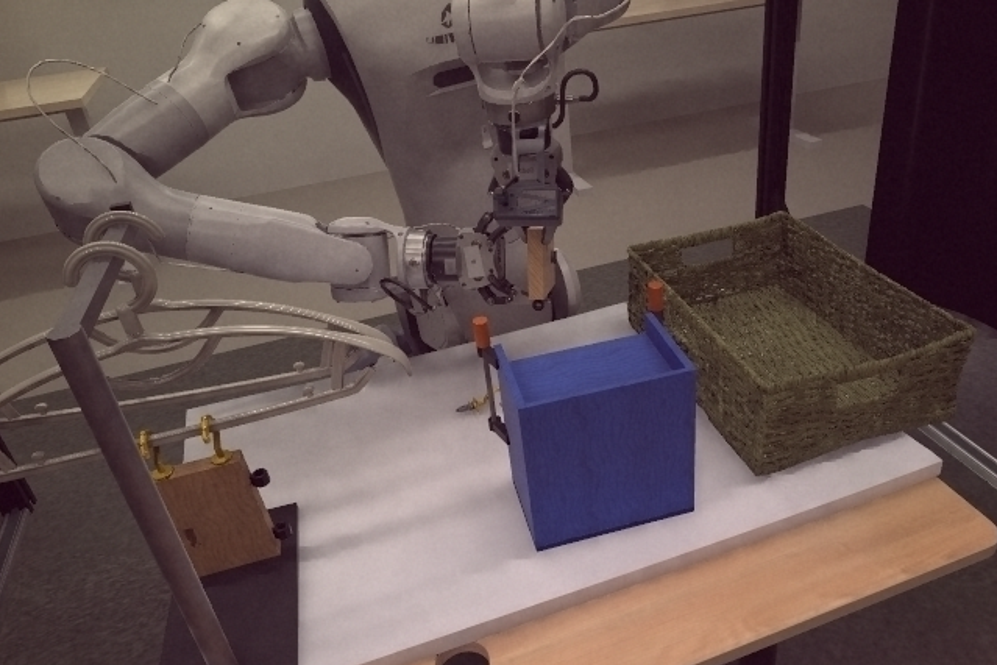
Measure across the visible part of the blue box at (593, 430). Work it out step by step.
Real size ≈ 19.2 cm
Opposite edges: (508, 449), (695, 408)
Size in the image = √((695 - 508)² + (449 - 408)²) = 191 px
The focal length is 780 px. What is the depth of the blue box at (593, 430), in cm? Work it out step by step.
Depth = focal length · real size / size in the image = 780 · 19.2 / 191 = 78.4 cm
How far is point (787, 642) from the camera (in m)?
1.409
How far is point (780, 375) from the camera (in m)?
0.997
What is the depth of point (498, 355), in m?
0.769
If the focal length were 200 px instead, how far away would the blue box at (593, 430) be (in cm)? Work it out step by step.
Depth = focal length · real size / size in the image = 200 · 19.2 / 191 = 20.1 cm
